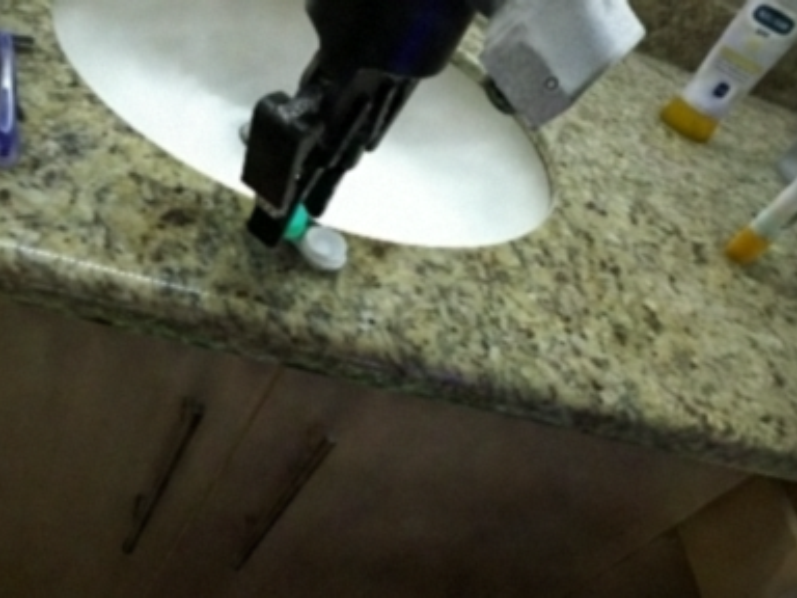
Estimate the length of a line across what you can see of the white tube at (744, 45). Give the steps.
Physical size ≈ 5.5 cm
Edges: (726, 29), (769, 68)
Apparent size = √((769 - 726)² + (68 - 29)²) = 58 px
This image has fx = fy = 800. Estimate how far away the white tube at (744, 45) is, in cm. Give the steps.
Depth = focal length · physical size / apparent size = 800 · 5.5 / 58 = 75.9 cm
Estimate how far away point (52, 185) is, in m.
0.445
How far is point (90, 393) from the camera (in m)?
0.532
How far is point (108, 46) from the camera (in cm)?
72.1
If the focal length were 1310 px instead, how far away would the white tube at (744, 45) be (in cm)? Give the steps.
Depth = focal length · physical size / apparent size = 1310 · 5.5 / 58 = 124.2 cm
